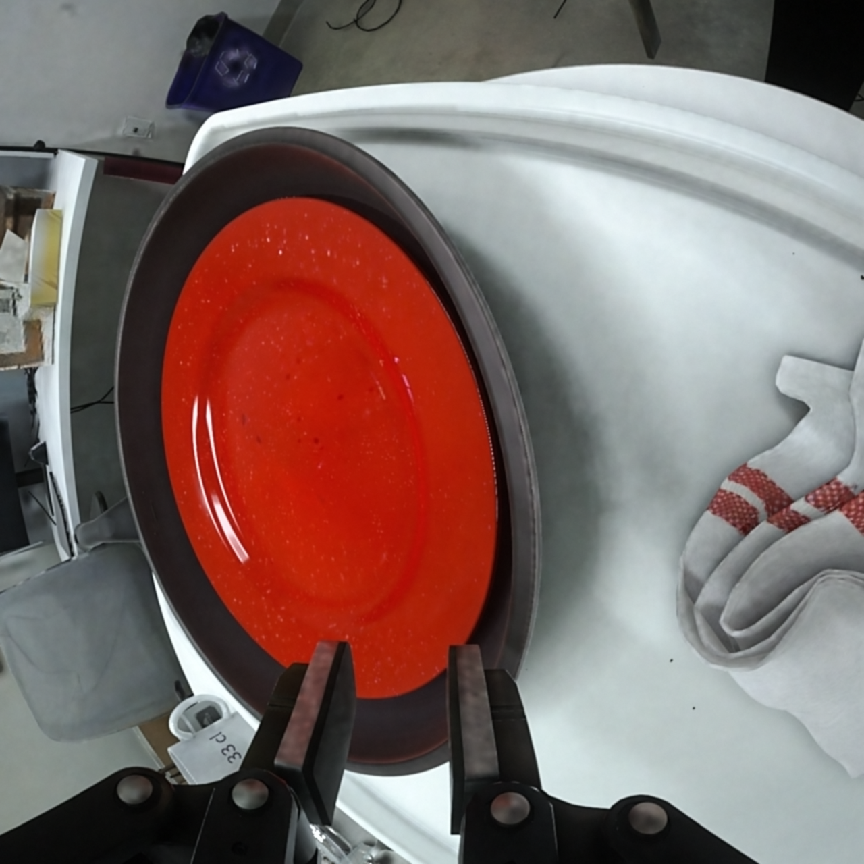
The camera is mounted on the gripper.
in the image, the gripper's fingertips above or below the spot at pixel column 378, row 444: Below
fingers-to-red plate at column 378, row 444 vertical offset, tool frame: 31 mm up
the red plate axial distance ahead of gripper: 102 mm
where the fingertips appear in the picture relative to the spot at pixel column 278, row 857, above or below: Above
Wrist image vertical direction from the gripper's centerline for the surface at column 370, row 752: Down
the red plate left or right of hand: Left
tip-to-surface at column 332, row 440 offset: 38 mm left, 29 mm up and 117 mm forward
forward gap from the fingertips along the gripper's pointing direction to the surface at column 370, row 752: 56 mm
